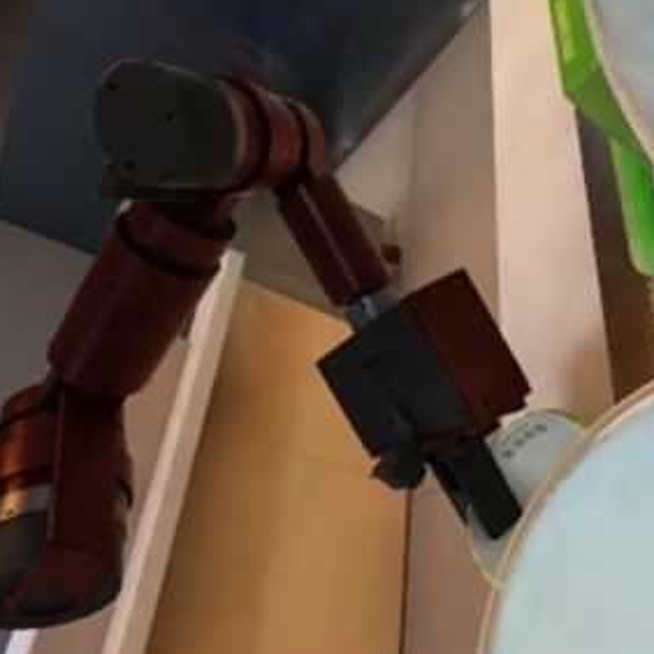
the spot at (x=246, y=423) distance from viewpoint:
1764mm
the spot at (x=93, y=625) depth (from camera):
1405mm
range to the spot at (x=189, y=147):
301mm
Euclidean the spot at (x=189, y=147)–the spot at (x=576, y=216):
348mm
